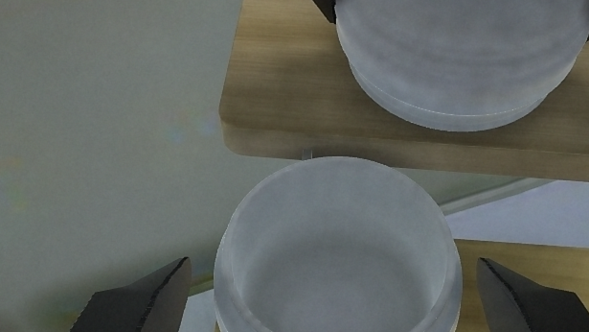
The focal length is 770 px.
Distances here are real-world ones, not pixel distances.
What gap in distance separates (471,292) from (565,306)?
7.4cm

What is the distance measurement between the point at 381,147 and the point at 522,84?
44mm

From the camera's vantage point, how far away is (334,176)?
19.7cm

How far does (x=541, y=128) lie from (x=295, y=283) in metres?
0.079

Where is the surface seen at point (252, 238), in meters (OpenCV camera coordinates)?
(-0.011, 0.018, 0.197)

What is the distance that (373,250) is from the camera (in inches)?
8.56

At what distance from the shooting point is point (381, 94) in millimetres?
184

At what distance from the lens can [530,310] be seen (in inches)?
5.68

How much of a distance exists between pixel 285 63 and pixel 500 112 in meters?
0.064

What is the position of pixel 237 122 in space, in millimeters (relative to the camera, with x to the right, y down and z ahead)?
(-14, -11, 199)

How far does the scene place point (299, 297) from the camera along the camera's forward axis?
21.4 centimetres

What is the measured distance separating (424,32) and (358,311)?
85 millimetres

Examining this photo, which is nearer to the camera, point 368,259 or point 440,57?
point 440,57

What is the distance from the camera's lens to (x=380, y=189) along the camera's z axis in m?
0.196

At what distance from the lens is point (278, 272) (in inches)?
8.50

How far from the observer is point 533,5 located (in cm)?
15.6

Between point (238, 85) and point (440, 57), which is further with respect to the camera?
point (238, 85)

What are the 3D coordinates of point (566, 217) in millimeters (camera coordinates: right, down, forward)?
(142, 27, 397)

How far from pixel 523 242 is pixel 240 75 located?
9.14 inches

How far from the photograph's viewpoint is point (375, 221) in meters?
0.209
